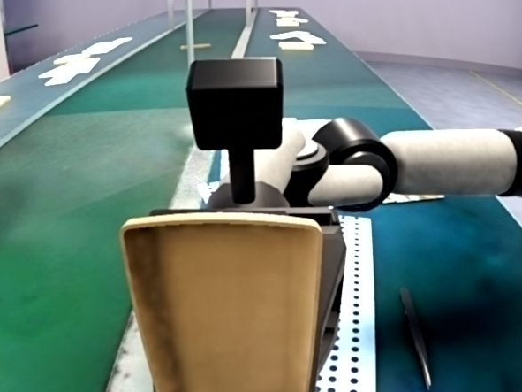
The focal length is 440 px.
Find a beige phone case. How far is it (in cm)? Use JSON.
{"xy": [219, 276], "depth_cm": 13.2}
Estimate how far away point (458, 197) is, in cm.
62.4
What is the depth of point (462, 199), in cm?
62.0
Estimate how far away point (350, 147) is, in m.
0.316
